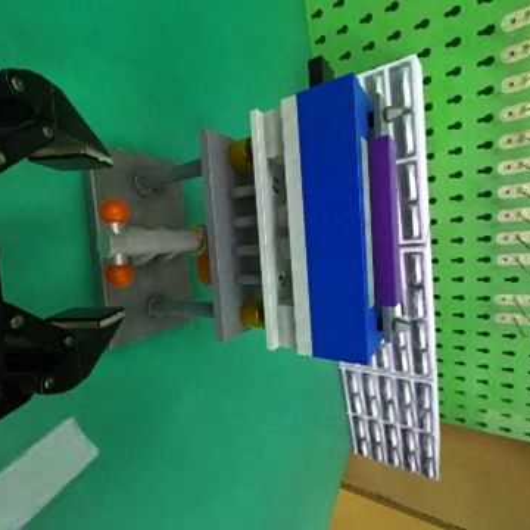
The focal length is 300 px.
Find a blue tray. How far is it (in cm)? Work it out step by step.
Location: (345, 251)
Endpoints: (333, 79), (350, 363)
Size in pixels = √((350 - 333)² + (363 - 79)²) = 285 px
True size ≈ 14.8 cm
Distance from the camera = focal length · true size / size in pixels = 300 · 14.8 / 285 = 15.6 cm
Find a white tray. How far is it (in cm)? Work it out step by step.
Location: (281, 327)
Endpoints: (273, 109), (288, 347)
Size in pixels = √((288 - 273)² + (347 - 109)²) = 238 px
True size ≈ 14.7 cm
Distance from the camera = focal length · true size / size in pixels = 300 · 14.7 / 238 = 18.5 cm
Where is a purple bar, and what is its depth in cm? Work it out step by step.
Location: (389, 223)
Endpoints: (378, 92), (390, 343)
Size in pixels = √((390 - 378)² + (343 - 92)²) = 251 px
True size ≈ 13.8 cm
Distance from the camera = focal length · true size / size in pixels = 300 · 13.8 / 251 = 16.5 cm
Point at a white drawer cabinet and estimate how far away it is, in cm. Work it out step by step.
Location: (408, 414)
Endpoints: (352, 428), (438, 414)
Size in pixels = √((438 - 352)² + (428 - 414)²) = 87 px
True size ≈ 23.4 cm
Distance from the camera = focal length · true size / size in pixels = 300 · 23.4 / 87 = 80.7 cm
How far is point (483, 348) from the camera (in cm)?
75.6
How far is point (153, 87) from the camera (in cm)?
32.1
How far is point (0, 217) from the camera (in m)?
0.209
